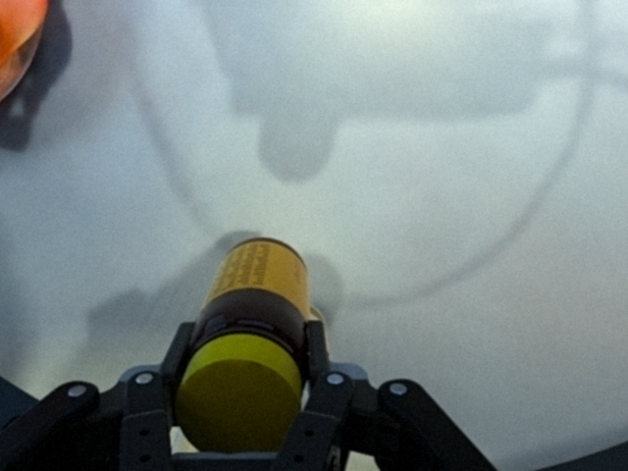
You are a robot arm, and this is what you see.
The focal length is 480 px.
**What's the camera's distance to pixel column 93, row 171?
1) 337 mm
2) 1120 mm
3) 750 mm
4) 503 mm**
1) 337 mm

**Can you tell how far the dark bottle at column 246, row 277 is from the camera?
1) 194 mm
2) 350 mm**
1) 194 mm

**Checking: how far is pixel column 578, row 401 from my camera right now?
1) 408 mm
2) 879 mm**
1) 408 mm

